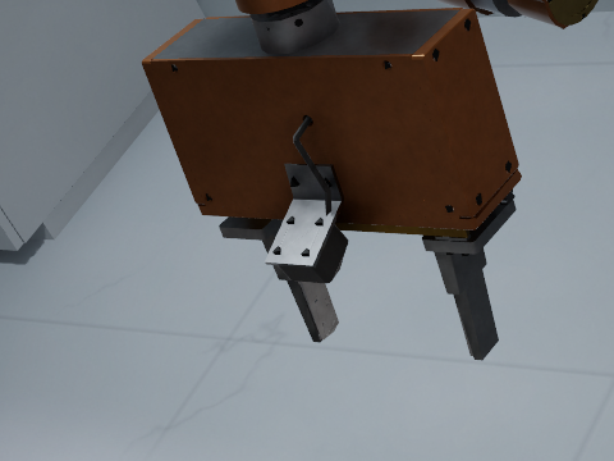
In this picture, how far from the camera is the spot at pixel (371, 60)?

70 cm from the camera.

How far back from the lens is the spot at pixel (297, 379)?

226 cm, roughly.

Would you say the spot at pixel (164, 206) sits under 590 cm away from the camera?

yes

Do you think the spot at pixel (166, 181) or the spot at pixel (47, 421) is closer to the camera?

the spot at pixel (47, 421)

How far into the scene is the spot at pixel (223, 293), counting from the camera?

The camera is 248 cm from the spot at pixel (223, 293).

